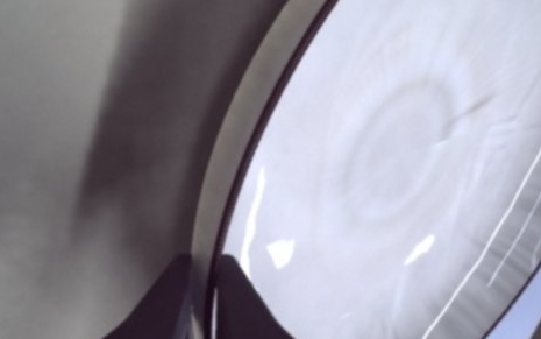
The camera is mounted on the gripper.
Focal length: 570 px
Is pixel (210, 272) or pixel (92, 303) the nearer one?
[A] pixel (210, 272)
[B] pixel (92, 303)
A
What's the camera depth reading for pixel (325, 85)?
[A] 6.8 cm
[B] 3.4 cm
[C] 13.7 cm
C
I'd like the distance from the camera to pixel (363, 310).
[A] 42.8 cm
[B] 197.4 cm
[C] 91.9 cm
[D] 19.9 cm
D
Pixel (460, 315) and pixel (229, 171): which one is nearer to the camera?
[A] pixel (229, 171)
[B] pixel (460, 315)
A
does pixel (393, 204) sit further than 10 cm away from the lens
[A] Yes
[B] No
A
Estimate the distance that separates pixel (210, 272) and pixel (325, 85).
[A] 5.7 cm
[B] 2.9 cm
A
Measure how far pixel (363, 310) and pixel (460, 315) are from each other.
[A] 5.0 cm
[B] 2.4 cm
[C] 10.6 cm
A
